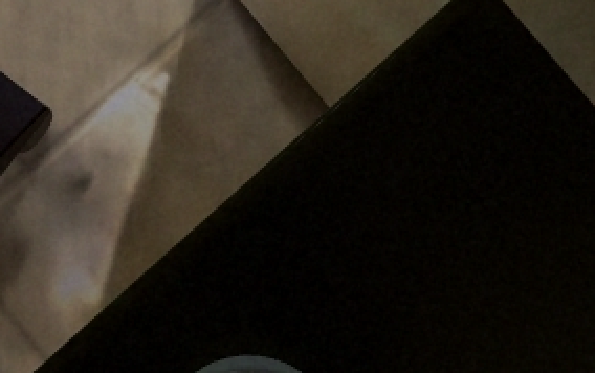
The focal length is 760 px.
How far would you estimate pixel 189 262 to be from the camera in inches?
7.13

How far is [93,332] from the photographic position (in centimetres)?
17.7

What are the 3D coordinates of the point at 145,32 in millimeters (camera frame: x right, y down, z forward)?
(-186, -184, 934)

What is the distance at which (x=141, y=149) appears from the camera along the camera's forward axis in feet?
3.018

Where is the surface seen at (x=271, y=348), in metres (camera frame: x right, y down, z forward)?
(-0.006, 0.039, 0.181)

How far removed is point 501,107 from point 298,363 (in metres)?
0.079

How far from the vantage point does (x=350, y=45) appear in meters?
0.714

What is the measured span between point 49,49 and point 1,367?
0.392 meters

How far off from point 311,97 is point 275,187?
0.769m

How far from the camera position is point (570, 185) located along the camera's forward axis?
0.192m

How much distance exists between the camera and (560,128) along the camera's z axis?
19.3cm

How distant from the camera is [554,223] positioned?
19.1cm

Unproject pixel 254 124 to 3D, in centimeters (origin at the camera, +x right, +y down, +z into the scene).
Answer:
(-5.4, -7.3, 93.6)

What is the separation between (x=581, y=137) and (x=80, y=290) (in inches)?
31.08

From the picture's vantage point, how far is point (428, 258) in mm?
187

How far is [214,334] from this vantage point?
0.180m
